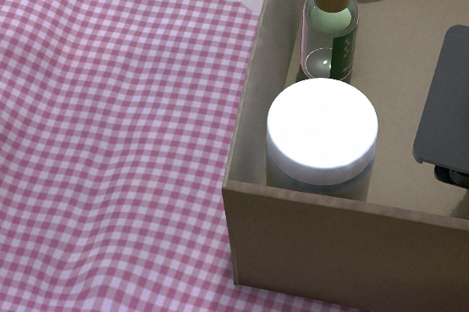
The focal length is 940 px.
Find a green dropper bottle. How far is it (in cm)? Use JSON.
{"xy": [320, 40], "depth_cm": 51.9}
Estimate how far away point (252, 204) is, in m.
0.407
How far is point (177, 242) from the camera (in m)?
0.506
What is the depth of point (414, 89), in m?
0.546
